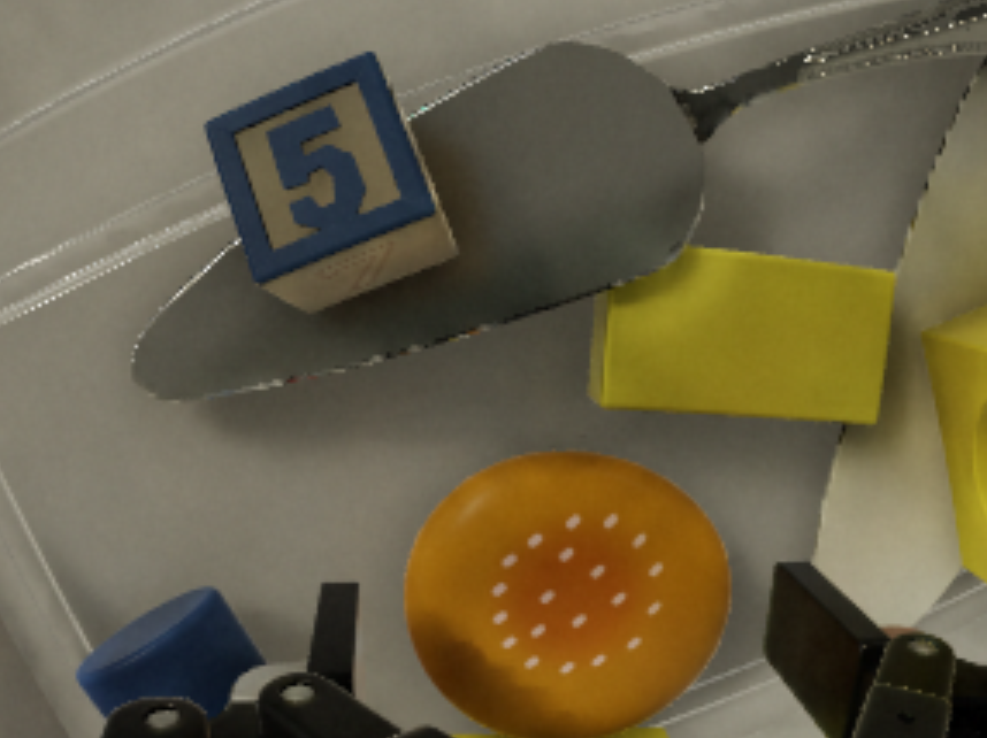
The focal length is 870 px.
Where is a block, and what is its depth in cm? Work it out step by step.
Position in the image: (364, 201)
Endpoints: (235, 224), (417, 151)
Size in the image = √((417 − 235)² + (224 − 151)²) = 196 px
True size ≈ 3.0 cm
Distance = focal length × true size / size in the image = 870 × 3.0 / 196 = 13.3 cm
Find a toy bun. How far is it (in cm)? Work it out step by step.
Position in the image: (515, 632)
Endpoints: (404, 598), (730, 598)
Size in the image = 730 − 404 = 326 px
True size ≈ 6.8 cm
Distance = focal length × true size / size in the image = 870 × 6.8 / 326 = 18.1 cm
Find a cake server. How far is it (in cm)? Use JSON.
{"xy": [588, 156], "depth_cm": 14.9}
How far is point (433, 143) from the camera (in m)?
0.15
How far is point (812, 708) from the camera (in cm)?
14.5
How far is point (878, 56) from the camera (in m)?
0.14
